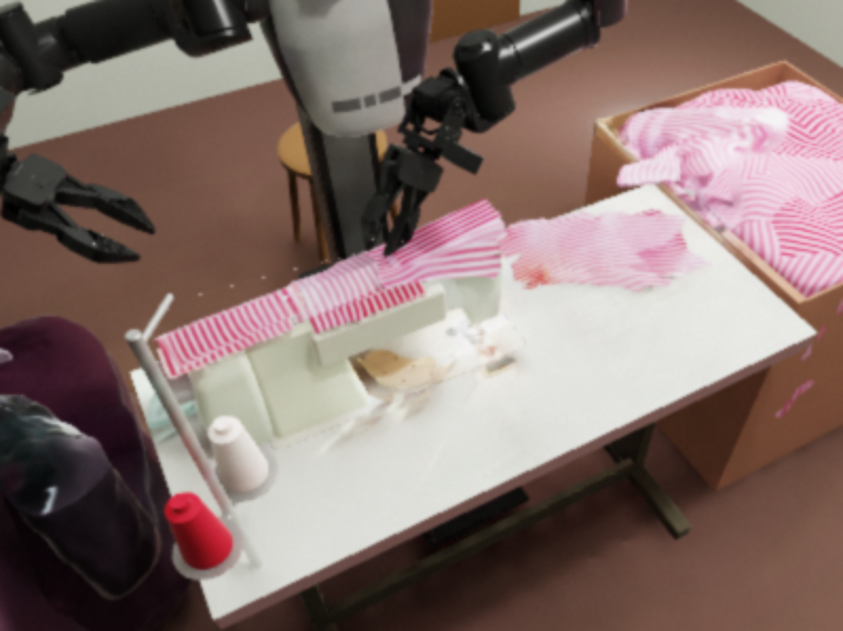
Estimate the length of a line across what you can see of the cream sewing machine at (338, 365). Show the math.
True size ≈ 56.1 cm
Endpoints: (201, 423), (500, 297)
Size in pixels = √((500 − 201)² + (423 − 297)²) = 324 px
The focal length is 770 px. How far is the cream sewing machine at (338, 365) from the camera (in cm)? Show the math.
Depth = focal length × true size ÷ size in pixels = 770 × 56.1 ÷ 324 = 133.3 cm
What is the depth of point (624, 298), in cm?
159.0
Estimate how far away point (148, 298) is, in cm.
261.3
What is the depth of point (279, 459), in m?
1.34
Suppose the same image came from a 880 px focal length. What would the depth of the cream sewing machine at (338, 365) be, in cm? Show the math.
Depth = focal length × true size ÷ size in pixels = 880 × 56.1 ÷ 324 = 152.4 cm
